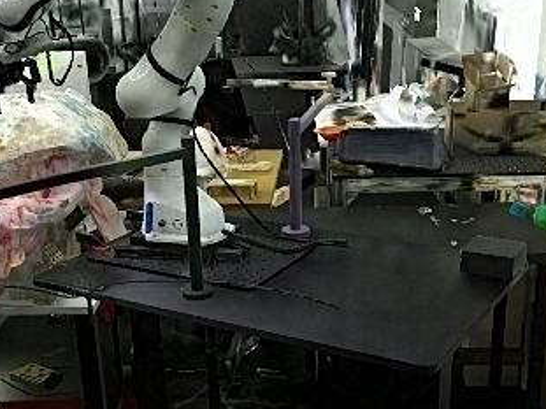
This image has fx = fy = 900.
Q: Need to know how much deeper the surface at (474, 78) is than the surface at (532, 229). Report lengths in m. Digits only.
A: 0.5
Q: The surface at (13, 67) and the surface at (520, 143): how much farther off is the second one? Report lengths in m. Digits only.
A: 1.2
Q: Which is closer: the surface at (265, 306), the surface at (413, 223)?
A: surface at (265, 306)
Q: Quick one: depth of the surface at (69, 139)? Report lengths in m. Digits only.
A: 2.5
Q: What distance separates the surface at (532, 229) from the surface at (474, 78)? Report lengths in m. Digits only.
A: 0.7
